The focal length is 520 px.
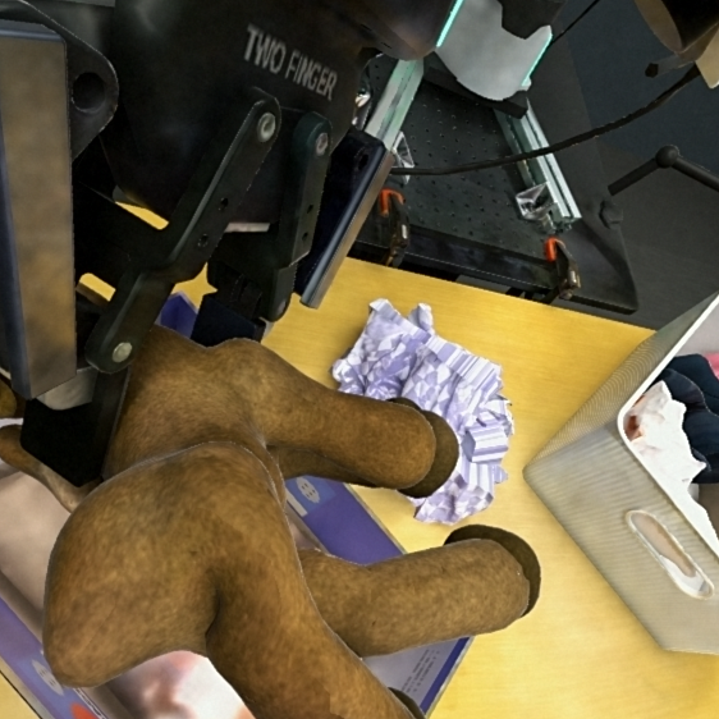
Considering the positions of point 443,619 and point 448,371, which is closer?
point 443,619

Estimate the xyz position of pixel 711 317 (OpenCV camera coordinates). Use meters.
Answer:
(0.494, -0.057, 0.707)

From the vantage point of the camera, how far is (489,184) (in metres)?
0.794

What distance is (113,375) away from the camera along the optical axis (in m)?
0.124

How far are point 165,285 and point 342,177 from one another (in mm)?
80

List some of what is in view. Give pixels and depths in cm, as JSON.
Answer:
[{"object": "brown plush toy", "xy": [288, 613], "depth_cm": 10.1}]

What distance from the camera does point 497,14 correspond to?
28.12 inches

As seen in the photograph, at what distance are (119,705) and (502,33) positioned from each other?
83.9cm

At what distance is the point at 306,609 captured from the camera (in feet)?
0.348

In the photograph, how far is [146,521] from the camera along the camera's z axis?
0.339ft

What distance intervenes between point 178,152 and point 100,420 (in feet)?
0.211

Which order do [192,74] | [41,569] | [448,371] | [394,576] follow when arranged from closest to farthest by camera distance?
1. [192,74]
2. [394,576]
3. [41,569]
4. [448,371]

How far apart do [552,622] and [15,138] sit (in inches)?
23.79

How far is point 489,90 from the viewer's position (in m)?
0.784

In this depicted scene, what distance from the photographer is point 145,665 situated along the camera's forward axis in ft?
0.937

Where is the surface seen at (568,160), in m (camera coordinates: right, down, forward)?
(0.373, -0.349, 0.932)

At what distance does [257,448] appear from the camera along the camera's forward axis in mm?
138

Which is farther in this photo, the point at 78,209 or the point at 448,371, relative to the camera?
the point at 448,371
